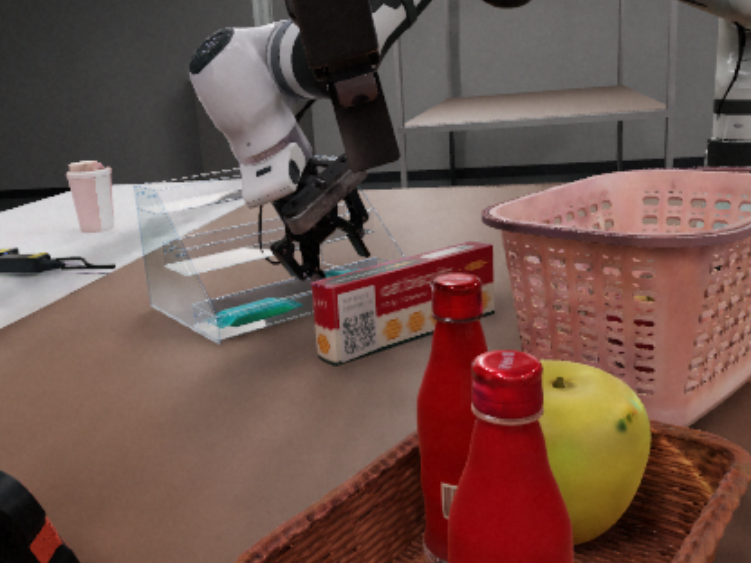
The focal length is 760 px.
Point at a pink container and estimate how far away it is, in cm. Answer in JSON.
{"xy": [92, 217], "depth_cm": 170.8}
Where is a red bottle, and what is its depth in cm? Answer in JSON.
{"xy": [490, 536], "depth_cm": 30.5}
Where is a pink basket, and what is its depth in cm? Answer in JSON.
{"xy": [694, 372], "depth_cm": 58.7}
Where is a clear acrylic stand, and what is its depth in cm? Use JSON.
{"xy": [163, 242], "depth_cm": 100.2}
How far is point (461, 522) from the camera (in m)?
0.316
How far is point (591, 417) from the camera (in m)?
0.439
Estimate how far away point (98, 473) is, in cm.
63.9
